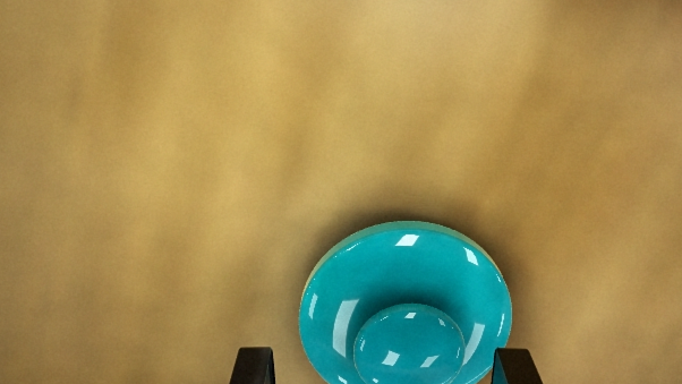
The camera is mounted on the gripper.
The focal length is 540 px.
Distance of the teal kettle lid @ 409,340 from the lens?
about 0.126 m
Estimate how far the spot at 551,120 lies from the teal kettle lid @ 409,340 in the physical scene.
about 0.063 m
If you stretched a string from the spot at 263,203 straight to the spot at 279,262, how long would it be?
about 0.018 m
